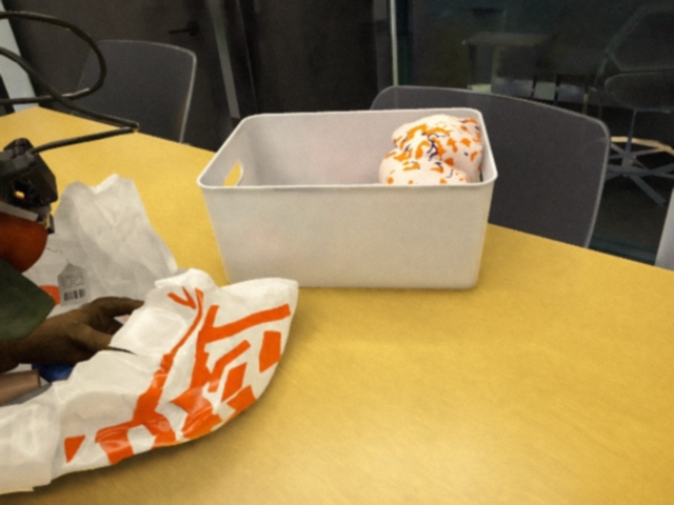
Pick the nearer of the surface at (369,356) and the surface at (417,453). Format: JSON
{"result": "surface at (417,453)"}
Report the depth value at the surface at (486,444). Give it in inches. Format: JSON
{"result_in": 22.6}
Am I right that the surface at (463,433) is closer to the camera than the surface at (53,445), or not? Format: JSON
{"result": false}
Depth check: which is nearer the camera, the surface at (317,345) or the surface at (286,455)? Format: JSON
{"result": "surface at (286,455)"}
Now find how far the surface at (317,345) is from the surface at (417,453). Give it in inches. Format: JSON
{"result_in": 7.8}
